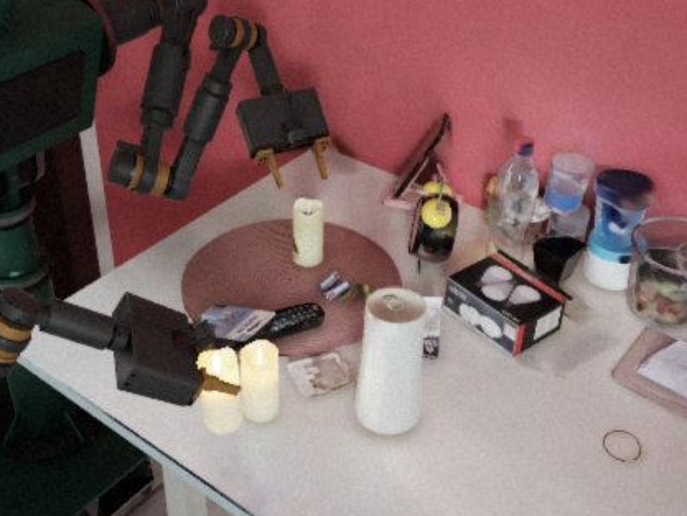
Of the tall cylinder at (387,361) and the surface at (78,2), the more remote from the camera is the surface at (78,2).
Of the lit yellow candle at (224,417) and the clear cup at (579,172), the more remote from the camera is the clear cup.
Of the black light bulb box at (498,294) and the surface at (443,79), the more remote from the camera is the surface at (443,79).
